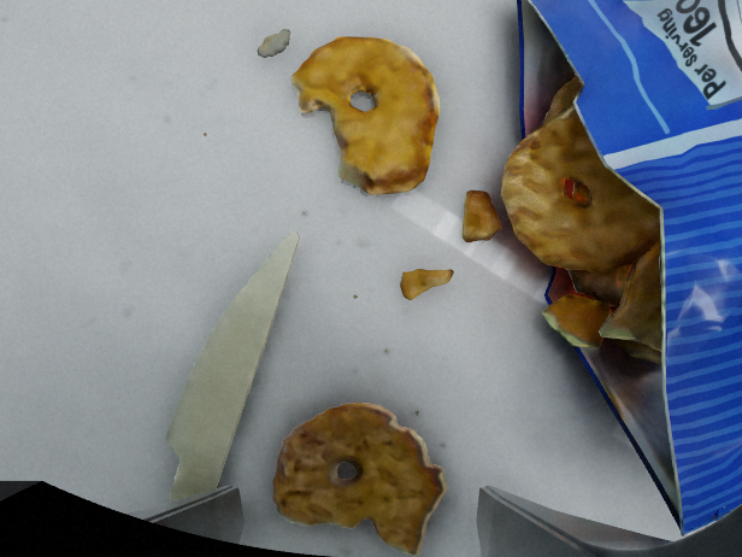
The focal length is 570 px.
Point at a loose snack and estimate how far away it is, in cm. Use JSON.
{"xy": [392, 469], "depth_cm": 14.1}
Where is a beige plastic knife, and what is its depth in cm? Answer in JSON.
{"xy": [196, 450], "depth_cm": 14.3}
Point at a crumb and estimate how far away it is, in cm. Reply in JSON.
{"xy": [269, 48], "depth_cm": 14.9}
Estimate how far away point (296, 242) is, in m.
0.146
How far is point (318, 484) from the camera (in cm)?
14.0
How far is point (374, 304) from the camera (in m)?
0.149
